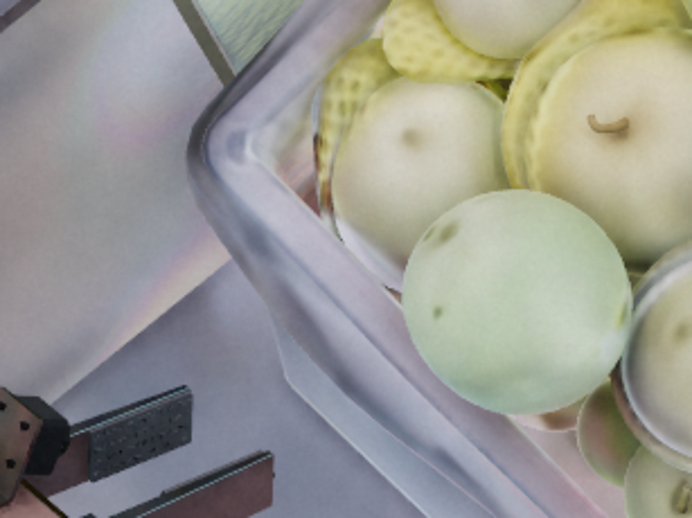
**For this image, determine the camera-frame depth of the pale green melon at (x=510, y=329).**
1.53 m from the camera.

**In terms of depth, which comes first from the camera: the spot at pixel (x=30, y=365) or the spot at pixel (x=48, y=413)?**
The spot at pixel (x=48, y=413), I think.

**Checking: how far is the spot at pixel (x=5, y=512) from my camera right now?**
Its depth is about 1.37 m.

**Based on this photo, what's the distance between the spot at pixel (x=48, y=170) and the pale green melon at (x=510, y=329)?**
roughly 0.42 m

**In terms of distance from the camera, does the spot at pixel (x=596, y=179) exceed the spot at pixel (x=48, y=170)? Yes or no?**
No.

